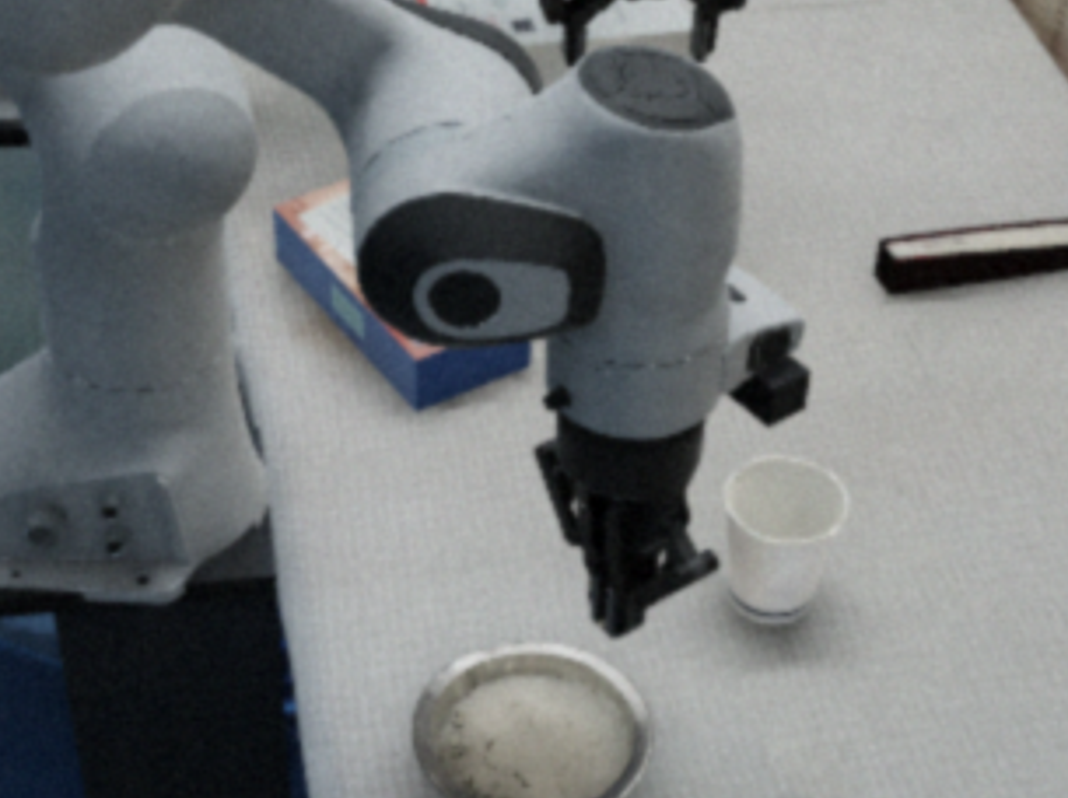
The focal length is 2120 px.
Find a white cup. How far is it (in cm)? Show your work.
Position in the image: (782, 526)
Endpoints: (784, 459), (784, 622)
Size in pixels = 622 - 459 = 163 px
True size ≈ 10.0 cm
Depth = focal length · true size / size in pixels = 2120 · 10.0 / 163 = 130.1 cm
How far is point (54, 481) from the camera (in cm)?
126.9
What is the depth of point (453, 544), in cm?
135.7
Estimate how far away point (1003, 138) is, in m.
1.709
